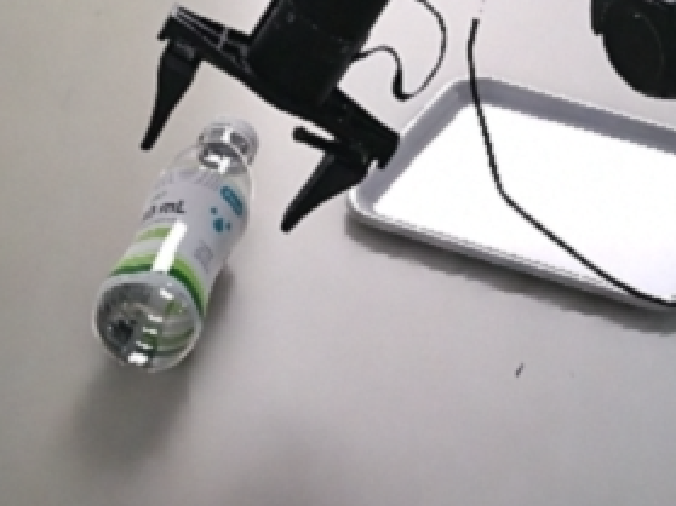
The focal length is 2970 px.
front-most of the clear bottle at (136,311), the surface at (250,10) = clear bottle at (136,311)
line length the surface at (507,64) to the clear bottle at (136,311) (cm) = 44
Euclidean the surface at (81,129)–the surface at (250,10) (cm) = 20
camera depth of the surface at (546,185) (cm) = 205
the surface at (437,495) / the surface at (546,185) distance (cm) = 33
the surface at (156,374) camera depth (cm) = 190
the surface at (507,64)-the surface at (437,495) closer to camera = surface at (437,495)
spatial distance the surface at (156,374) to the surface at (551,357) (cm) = 25
